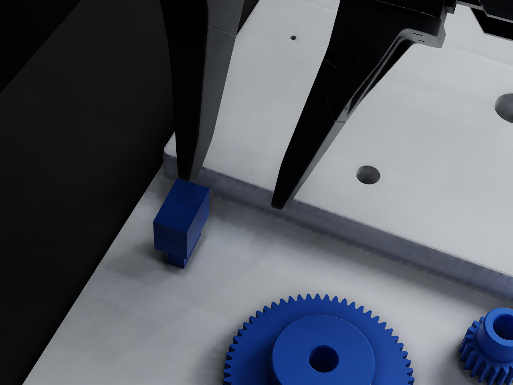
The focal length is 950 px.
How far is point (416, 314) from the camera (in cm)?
33.6
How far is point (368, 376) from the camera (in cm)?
29.7
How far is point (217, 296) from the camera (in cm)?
33.7
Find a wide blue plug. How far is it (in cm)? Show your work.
Position in the image: (187, 213)
Edge pixels: (165, 252), (198, 184)
Size in pixels = √((198 − 165)² + (252 − 184)²) = 76 px
Physical size ≈ 2.6 cm
Depth = focal length × physical size ÷ size in pixels = 950 × 2.6 ÷ 76 = 32.5 cm
